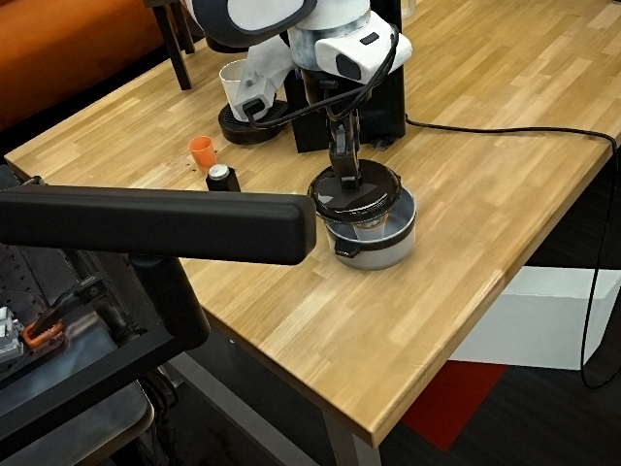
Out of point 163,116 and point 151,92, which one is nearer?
point 163,116

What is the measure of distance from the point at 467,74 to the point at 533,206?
36.9 cm

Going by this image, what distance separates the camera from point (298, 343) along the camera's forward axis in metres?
0.707

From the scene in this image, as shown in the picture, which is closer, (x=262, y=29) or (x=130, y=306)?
(x=262, y=29)

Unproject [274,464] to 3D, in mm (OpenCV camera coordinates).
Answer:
(-86, 548, 1366)

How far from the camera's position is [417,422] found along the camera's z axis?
4.543 ft

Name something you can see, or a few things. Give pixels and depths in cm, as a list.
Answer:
- dark brown small stool (186, 39): 127.8 cm
- coffee machine power cord (595, 275): 103.9 cm
- small orange cup (207, 149): 93.9 cm

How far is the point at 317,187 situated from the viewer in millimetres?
754

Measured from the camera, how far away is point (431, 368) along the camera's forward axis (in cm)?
67.1

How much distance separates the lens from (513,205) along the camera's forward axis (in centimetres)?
81.8

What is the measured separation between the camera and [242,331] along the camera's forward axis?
73.3 cm

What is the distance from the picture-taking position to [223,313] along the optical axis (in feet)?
2.489

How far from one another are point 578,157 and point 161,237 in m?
0.765

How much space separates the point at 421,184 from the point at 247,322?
1.118 ft

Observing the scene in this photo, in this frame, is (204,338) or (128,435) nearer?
(204,338)

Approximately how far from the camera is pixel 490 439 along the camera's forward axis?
4.367 feet

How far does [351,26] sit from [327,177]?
241 millimetres

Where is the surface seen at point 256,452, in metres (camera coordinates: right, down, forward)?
(-0.130, 0.531, 1.393)
